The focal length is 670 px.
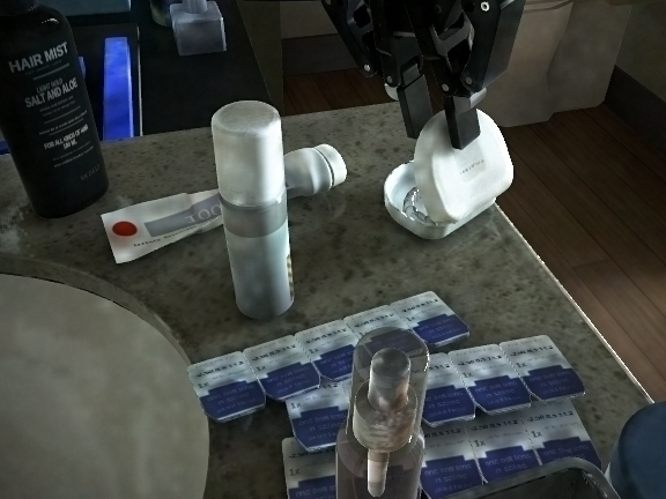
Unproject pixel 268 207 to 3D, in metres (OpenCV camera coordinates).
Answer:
(-0.032, -0.021, 0.340)

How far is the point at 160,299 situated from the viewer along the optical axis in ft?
1.318

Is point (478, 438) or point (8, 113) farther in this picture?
point (8, 113)

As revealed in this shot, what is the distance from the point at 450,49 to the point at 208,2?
65.1 centimetres

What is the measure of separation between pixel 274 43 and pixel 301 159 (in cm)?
175.8

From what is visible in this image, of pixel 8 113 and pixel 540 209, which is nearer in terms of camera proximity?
pixel 8 113

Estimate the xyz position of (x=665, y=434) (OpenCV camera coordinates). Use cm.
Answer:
(13.5, 7.5, 26.4)

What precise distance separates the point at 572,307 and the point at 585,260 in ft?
4.811

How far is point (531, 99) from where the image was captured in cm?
224.5

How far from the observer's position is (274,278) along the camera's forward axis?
0.371 metres

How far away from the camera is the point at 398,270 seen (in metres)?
0.421

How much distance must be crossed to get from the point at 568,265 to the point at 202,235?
4.867 ft

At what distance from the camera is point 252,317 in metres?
0.388

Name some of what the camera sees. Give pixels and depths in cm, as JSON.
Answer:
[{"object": "white container", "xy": [449, 173], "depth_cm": 41.6}, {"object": "black bottle", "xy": [47, 96], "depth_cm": 40.8}, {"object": "small bottle", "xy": [261, 285], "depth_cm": 37.1}, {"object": "toothpaste tube", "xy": [138, 240], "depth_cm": 42.4}]

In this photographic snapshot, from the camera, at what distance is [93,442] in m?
0.443

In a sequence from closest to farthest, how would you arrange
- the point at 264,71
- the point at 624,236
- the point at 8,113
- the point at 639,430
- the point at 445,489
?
1. the point at 639,430
2. the point at 445,489
3. the point at 8,113
4. the point at 624,236
5. the point at 264,71

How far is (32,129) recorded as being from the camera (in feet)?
1.356

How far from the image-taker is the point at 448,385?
0.332 meters
